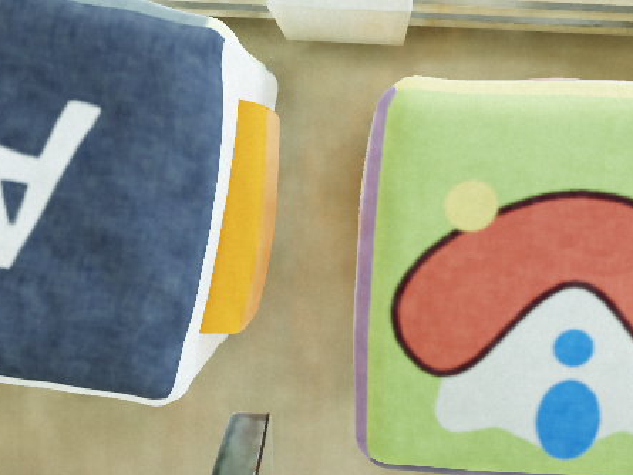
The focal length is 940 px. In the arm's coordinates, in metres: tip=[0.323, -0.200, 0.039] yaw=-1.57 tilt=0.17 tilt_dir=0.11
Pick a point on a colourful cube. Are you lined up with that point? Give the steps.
Colourful cube: at (497, 290)
Where the gripper would land: (508, 424)
Error right in the picture ≈ -0.003 m
Error up in the picture ≈ 0.026 m
Picture right, in the arm's axes = (cos(yaw), sin(yaw)) = (cos(-1.57), sin(-1.57)) = (0.001, -1.000)
Picture up, in the arm's axes = (-sin(yaw), cos(yaw)) = (1.000, 0.001)
Move = error right · picture right + error up · picture up = -0.003 · (0.001, -1.000) + 0.026 · (1.000, 0.001) = (0.026, 0.003) m
New position = tip + move = (0.323, -0.200) + (0.026, 0.003) = (0.349, -0.197) m
Length of the move = √(0.026² + 0.003²) = 0.026 m
Lined up (within 0.02 m)? 0.026 ≥ 0.02, so no
